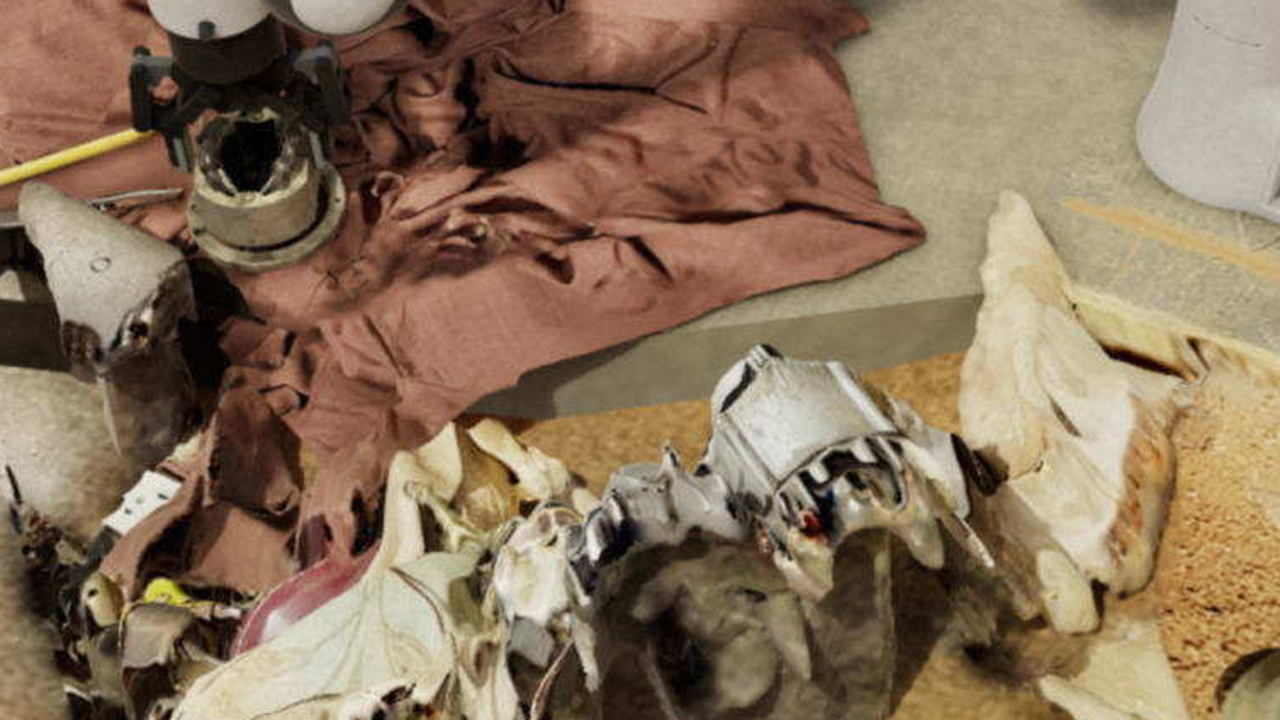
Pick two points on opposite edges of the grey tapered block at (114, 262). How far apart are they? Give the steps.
True size ≈ 8.5 cm
Opposite edges: (49, 285), (171, 244)
Size in pixels = √((171 − 49)² + (285 − 244)²) = 129 px
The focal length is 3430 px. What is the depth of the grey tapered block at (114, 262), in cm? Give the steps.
Distance from the camera = focal length × true size / size in pixels = 3430 × 8.5 / 129 = 226.0 cm
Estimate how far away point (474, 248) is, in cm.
236.0
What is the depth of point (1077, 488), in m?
2.22
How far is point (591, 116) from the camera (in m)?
2.42
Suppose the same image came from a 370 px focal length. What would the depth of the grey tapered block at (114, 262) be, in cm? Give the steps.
Distance from the camera = focal length × true size / size in pixels = 370 × 8.5 / 129 = 24.4 cm
